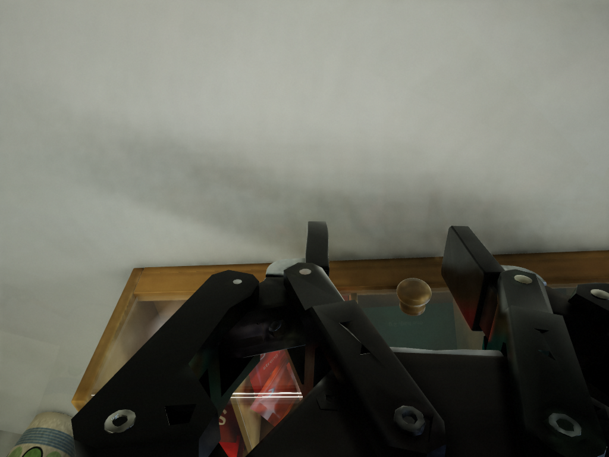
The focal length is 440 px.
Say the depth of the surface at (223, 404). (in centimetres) Roughly 11.0 centimetres from the viewpoint.
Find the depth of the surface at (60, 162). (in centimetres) Approximately 24.3 centimetres.
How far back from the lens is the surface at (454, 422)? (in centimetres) Looks like 7.9 centimetres.
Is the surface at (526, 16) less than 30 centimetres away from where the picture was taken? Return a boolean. true
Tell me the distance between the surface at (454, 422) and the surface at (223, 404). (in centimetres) ~5.7 centimetres
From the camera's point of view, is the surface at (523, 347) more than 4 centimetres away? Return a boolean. true
